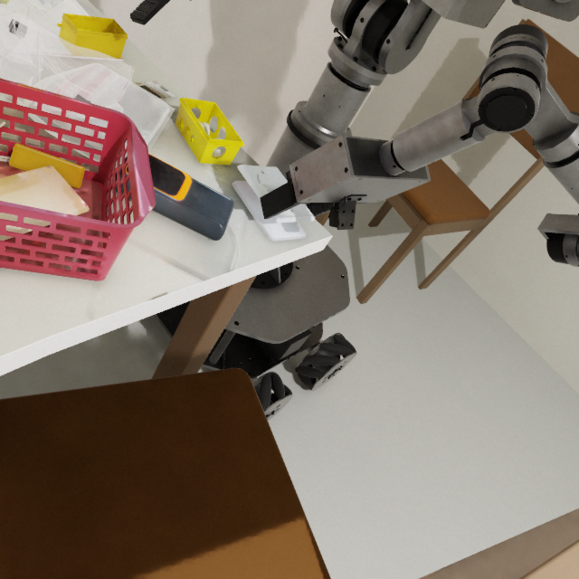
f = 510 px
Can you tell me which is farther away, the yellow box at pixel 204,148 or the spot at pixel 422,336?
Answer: spot at pixel 422,336
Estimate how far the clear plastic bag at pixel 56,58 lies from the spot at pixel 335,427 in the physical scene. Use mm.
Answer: 1175
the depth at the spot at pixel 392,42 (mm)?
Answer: 877
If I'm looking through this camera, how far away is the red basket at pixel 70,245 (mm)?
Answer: 449
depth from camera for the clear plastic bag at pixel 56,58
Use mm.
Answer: 659
